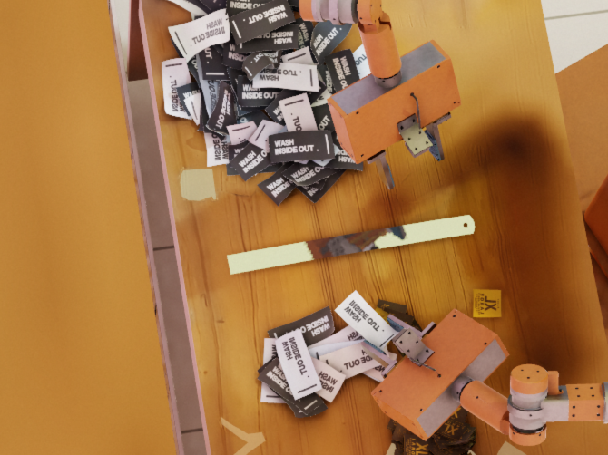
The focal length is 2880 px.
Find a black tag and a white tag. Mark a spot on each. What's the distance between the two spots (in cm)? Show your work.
Black tag: at (293, 150), depth ≈ 387.4 cm
White tag: at (367, 322), depth ≈ 376.7 cm
Offset across the image ≈ 24.9 cm
Depth offset = 387.4 - 376.7 = 10.7 cm
Straight-line distance = √(offset across the image² + depth offset²) = √(24.9² + 10.7²) = 27.1 cm
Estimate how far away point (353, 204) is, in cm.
388.3
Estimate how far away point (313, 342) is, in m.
3.819
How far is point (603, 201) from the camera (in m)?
4.269
